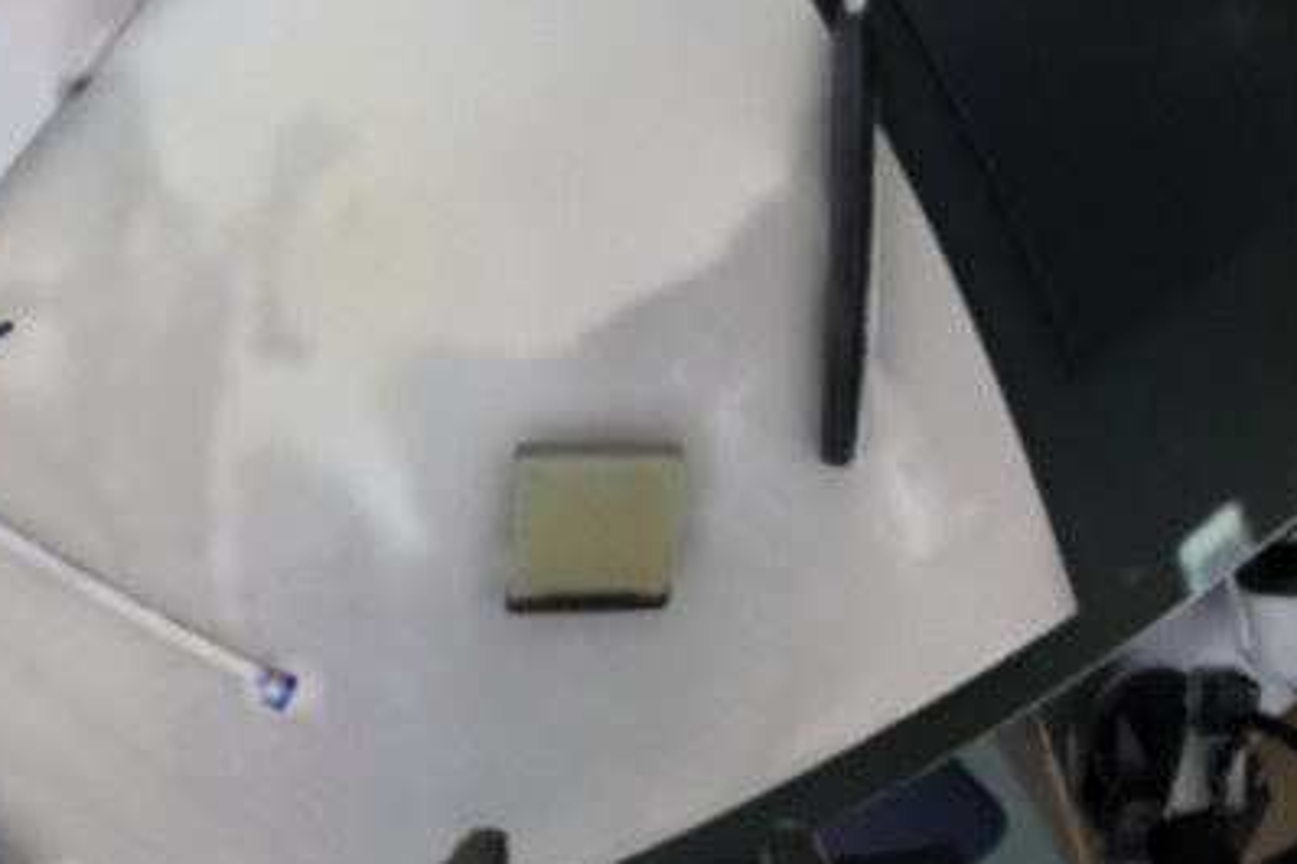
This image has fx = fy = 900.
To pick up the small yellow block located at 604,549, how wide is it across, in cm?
Roughly 3.2 centimeters.

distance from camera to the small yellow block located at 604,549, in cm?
17.6 centimeters.

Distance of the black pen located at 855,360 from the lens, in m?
0.161 meters, roughly.

